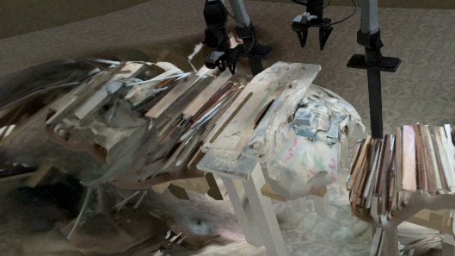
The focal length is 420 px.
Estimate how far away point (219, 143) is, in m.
1.57
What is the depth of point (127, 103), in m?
1.92
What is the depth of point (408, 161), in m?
1.47
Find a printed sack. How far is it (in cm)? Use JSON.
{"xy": [298, 168], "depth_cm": 146.8}
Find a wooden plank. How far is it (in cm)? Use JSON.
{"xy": [216, 82], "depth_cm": 174.2}
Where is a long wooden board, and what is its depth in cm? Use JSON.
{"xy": [261, 142], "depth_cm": 150.5}
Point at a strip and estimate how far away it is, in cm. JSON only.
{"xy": [359, 165], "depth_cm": 163.9}
